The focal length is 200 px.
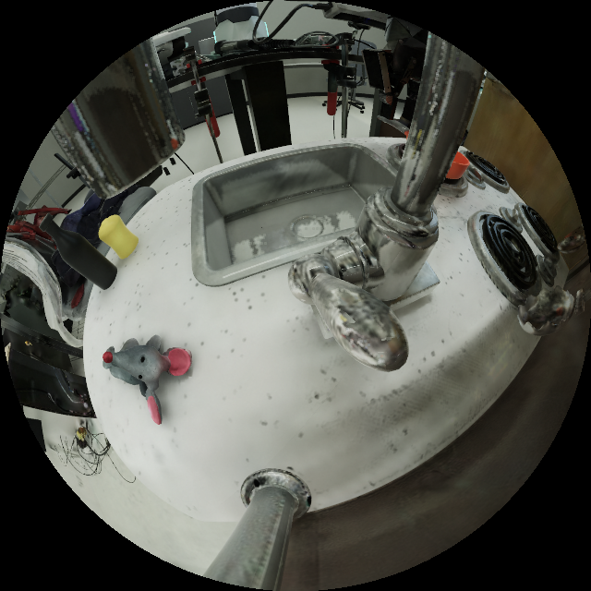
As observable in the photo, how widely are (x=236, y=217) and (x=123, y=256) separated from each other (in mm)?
167

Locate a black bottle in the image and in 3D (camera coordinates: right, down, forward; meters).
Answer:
(101, 276), at (-0.203, -0.020, 0.144)

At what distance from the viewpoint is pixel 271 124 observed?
0.347 m

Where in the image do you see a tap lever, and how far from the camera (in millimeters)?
(317, 285), 78 millimeters

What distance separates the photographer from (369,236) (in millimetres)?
83

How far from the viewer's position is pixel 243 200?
0.874 feet

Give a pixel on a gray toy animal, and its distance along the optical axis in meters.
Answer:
(130, 368), 0.090 meters

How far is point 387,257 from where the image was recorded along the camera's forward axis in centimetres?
8.1

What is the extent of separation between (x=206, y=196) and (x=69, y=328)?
1547mm

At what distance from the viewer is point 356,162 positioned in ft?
0.832

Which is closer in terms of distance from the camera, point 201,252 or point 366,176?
point 201,252

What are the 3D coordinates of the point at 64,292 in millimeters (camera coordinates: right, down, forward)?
(-672, -9, 314)

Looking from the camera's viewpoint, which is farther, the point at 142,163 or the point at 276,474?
the point at 276,474

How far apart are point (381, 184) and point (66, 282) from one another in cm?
65.6

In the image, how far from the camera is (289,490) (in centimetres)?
7.9

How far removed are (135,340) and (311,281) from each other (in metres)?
0.147

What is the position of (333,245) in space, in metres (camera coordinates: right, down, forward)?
(0.018, -0.024, 0.094)

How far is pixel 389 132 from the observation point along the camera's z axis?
0.886m

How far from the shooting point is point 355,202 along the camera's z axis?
0.899 feet

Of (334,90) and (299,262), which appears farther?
(334,90)
